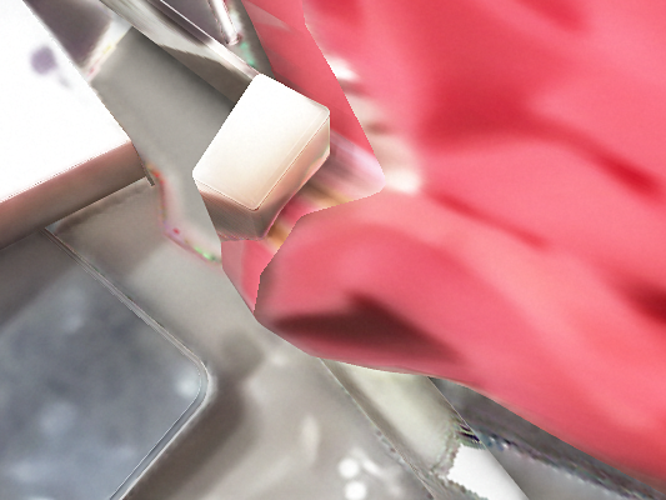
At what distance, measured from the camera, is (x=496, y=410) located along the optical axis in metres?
0.291

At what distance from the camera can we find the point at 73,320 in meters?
0.287

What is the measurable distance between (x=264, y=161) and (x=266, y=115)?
0.034 feet

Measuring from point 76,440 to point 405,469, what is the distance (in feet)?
0.303

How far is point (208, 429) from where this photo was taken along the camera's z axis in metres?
0.289

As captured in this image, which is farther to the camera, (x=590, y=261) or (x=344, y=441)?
(x=344, y=441)

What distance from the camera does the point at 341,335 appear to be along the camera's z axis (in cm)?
22.3

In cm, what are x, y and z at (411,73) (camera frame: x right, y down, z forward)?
(1.6, -3.7, 20.9)

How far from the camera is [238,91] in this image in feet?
0.882

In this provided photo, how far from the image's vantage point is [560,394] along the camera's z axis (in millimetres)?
192

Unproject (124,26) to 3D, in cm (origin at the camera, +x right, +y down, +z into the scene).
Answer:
(-6.6, -7.1, 32.0)

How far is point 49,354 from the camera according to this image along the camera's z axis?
28.5 centimetres

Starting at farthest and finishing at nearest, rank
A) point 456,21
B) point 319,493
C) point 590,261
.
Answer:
point 319,493 > point 456,21 > point 590,261

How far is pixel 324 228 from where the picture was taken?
0.220 meters

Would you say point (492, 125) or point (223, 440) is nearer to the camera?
point (492, 125)

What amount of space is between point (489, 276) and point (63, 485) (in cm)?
14.2

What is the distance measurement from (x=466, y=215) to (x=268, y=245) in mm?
51
